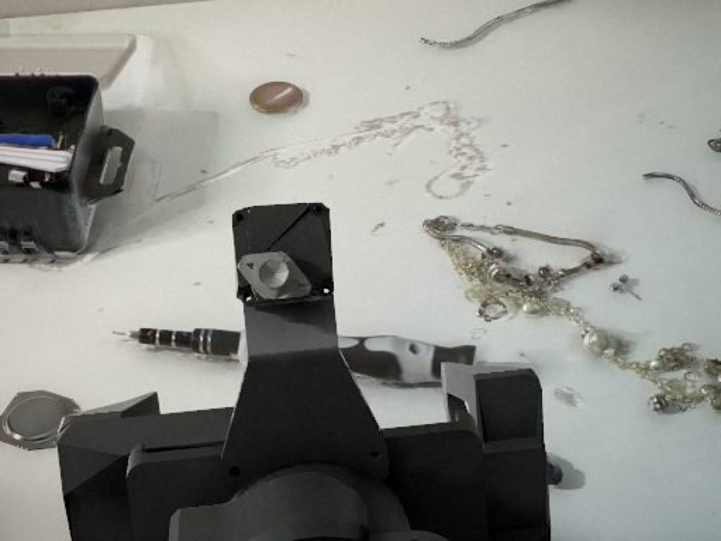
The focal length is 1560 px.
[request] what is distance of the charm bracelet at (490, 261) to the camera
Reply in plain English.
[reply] Along the camera's viewing axis, the charm bracelet at (490, 261) is 70.8 cm out.
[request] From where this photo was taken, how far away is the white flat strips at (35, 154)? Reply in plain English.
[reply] As far as I can tell, the white flat strips at (35, 154) are 71.8 cm from the camera.
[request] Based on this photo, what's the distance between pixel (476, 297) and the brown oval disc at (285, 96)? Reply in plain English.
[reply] As the crow flies, pixel (476, 297) to the brown oval disc at (285, 96) is 18.4 cm.
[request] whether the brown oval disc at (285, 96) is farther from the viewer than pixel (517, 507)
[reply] yes
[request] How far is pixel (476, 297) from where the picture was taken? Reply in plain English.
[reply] The z-distance from the camera to pixel (476, 297) is 70.0 cm.
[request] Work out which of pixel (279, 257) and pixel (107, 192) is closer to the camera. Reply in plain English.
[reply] Between pixel (279, 257) and pixel (107, 192), the one more in the foreground is pixel (279, 257).
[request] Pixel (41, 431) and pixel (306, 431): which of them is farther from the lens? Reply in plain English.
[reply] Checking pixel (41, 431) against pixel (306, 431), the farther from the camera turns out to be pixel (41, 431).
